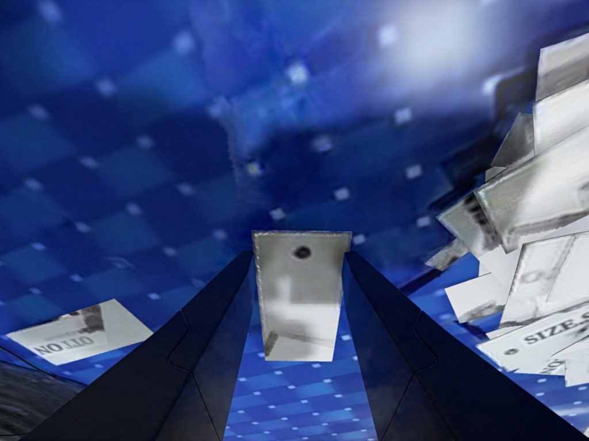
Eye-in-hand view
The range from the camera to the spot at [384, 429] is 0.075 metres.
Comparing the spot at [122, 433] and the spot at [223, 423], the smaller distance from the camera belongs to the spot at [122, 433].
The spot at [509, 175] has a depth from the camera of 0.093 metres.
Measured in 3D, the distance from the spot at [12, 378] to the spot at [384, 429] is 0.231 metres.
